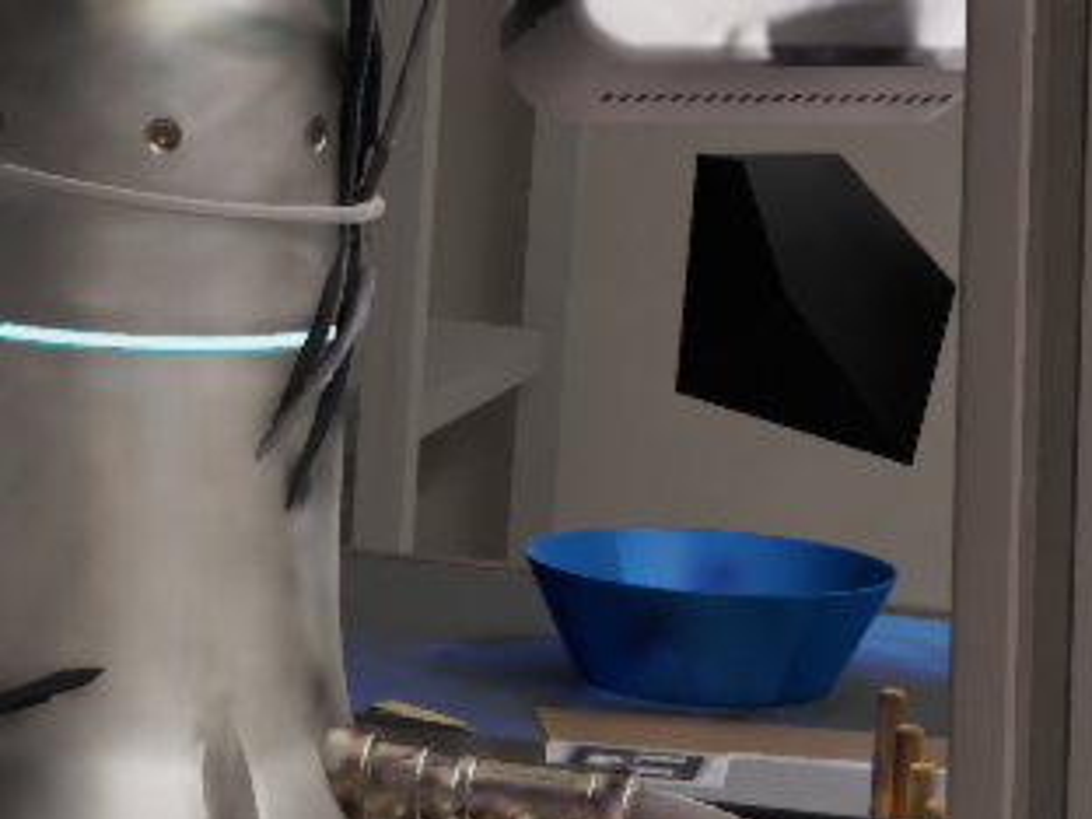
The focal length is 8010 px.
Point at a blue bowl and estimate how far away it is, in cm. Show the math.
Pixel: (628, 607)
Edge pixels: (553, 617), (874, 617)
Size in pixels = 874 − 553 = 321 px
Real size ≈ 12.6 cm
Distance = focal length × real size / size in pixels = 8010 × 12.6 / 321 = 314.4 cm
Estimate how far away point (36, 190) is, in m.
2.09
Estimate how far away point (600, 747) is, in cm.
301.2
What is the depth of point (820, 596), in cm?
312.0
